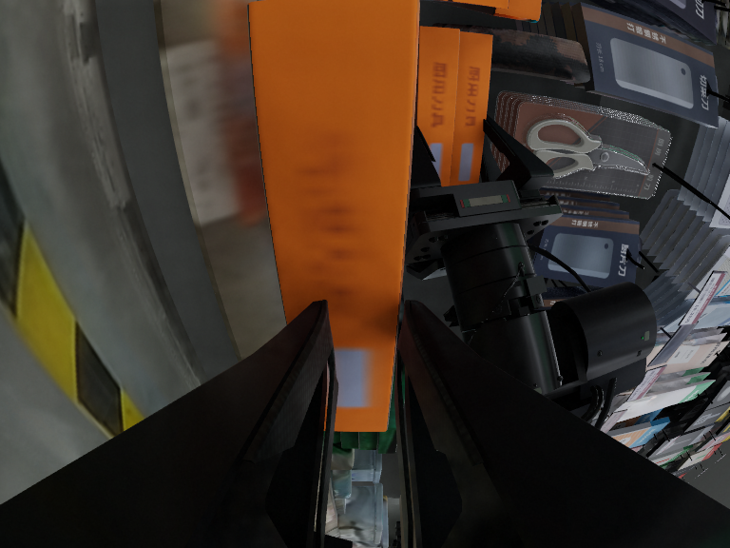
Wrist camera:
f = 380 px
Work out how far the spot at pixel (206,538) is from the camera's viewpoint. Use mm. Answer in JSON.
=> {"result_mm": 23}
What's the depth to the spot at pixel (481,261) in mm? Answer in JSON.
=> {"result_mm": 214}
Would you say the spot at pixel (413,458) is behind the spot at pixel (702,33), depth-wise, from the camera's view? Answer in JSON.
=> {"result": false}
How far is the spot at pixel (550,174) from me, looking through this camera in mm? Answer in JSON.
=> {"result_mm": 225}
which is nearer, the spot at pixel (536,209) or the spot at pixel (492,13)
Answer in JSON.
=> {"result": "spot at pixel (492,13)"}
